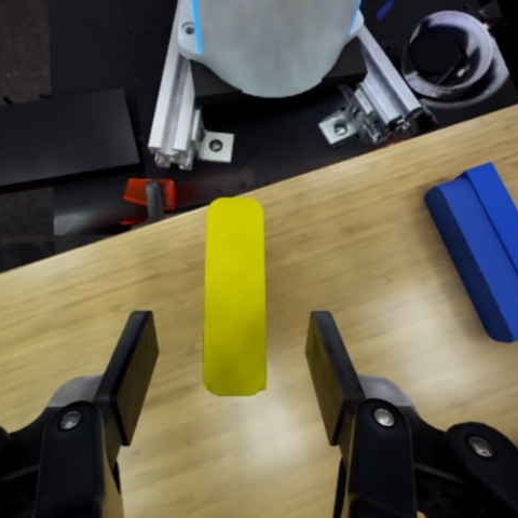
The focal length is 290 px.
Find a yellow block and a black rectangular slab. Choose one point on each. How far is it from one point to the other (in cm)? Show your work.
Yellow block: pixel (241, 356), depth ≈ 13.0 cm
Black rectangular slab: pixel (30, 147), depth ≈ 33.1 cm
Offset across the image ≈ 28.8 cm
Depth offset = 33.1 - 13.0 = 20.1 cm
Distance = √(offset across the image² + depth offset²) = √(28.8² + 20.1²) = 35.1 cm
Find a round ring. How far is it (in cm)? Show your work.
Position in the image: (427, 48)
Edge pixels: (423, 18), (470, 84)
Size in the image = √((470 - 423)² + (84 - 18)²) = 81 px
Physical size ≈ 9.1 cm
Distance from the camera = focal length × physical size / size in the image = 290 × 9.1 / 81 = 32.6 cm
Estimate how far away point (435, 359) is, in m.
0.221
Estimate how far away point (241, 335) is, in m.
0.132
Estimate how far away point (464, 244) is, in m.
0.216
